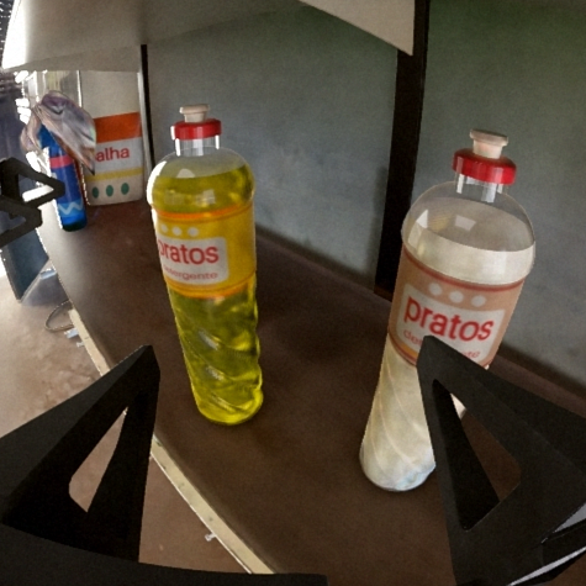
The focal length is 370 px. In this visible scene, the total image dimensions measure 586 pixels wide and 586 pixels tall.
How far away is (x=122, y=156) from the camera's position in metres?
0.67

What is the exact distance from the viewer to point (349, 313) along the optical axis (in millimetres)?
420

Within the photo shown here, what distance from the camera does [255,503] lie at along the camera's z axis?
234 mm

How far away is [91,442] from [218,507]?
0.20m

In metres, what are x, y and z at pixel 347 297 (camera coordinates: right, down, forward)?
(0.066, 0.006, 0.446)

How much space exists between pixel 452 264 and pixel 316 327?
27.4 centimetres

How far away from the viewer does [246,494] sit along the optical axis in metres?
0.24

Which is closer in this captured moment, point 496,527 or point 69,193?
point 496,527

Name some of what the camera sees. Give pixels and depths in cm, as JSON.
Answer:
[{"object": "yellow dish soap bottle", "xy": [217, 191], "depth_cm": 18.0}]

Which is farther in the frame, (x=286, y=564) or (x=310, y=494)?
(x=310, y=494)

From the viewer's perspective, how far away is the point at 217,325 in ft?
0.74

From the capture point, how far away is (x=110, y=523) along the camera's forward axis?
8.4cm

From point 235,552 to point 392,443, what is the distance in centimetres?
42.9

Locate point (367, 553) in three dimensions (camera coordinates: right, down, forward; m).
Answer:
(0.049, 0.175, 0.201)

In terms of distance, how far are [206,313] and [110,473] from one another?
0.442 ft

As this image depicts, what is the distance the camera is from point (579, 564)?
15.9 cm

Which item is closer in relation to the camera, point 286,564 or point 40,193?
point 286,564

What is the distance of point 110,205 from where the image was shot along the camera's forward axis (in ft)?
2.37
